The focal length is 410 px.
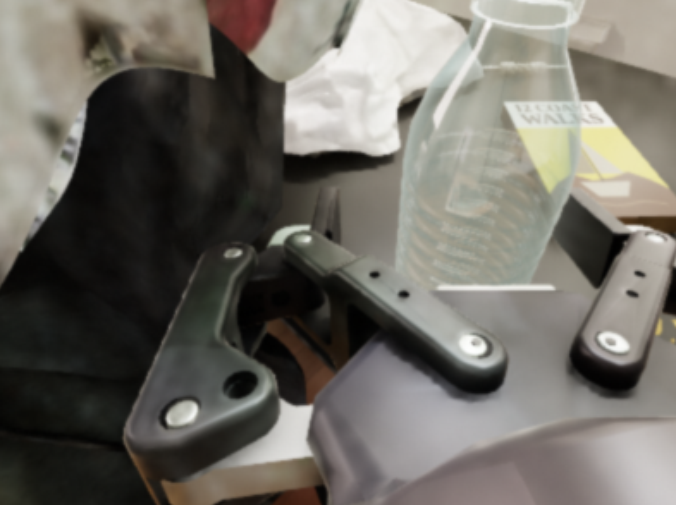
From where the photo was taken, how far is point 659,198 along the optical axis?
292mm

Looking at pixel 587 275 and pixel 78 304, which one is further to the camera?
pixel 78 304

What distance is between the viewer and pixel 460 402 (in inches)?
2.76

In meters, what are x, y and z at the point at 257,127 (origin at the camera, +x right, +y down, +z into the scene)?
(-0.049, -0.080, 0.255)

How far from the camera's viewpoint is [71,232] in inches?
11.72

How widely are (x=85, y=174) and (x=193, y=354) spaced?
0.256 metres

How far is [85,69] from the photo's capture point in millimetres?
93

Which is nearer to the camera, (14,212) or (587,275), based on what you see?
(14,212)

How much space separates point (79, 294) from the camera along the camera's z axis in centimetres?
38.1

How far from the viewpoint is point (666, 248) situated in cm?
10.1

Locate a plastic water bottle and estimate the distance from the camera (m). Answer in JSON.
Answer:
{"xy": [467, 170], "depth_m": 0.116}

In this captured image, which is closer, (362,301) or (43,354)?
(362,301)

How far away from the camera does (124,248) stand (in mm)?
323

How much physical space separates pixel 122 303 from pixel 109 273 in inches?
1.19

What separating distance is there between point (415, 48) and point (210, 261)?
1.349ft

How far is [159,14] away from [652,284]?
137 mm

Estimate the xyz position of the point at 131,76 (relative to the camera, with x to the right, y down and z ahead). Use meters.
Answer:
(-0.119, -0.106, 0.244)

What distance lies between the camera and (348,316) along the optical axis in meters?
0.096
